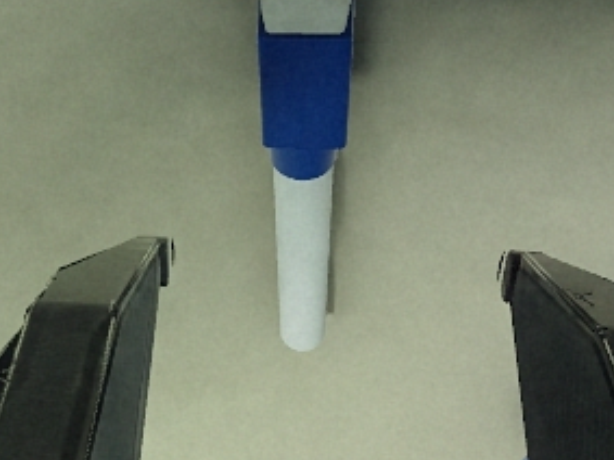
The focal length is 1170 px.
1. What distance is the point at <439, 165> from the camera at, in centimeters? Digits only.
18.6
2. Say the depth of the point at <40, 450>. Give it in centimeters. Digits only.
8.1
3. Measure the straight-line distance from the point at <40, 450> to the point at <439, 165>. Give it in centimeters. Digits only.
11.5
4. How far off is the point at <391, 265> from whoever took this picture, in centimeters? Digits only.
21.3
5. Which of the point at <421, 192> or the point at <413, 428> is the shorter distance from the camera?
point at <421, 192>
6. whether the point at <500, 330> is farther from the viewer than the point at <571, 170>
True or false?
True
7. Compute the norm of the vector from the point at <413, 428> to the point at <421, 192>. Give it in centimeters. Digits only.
10.4
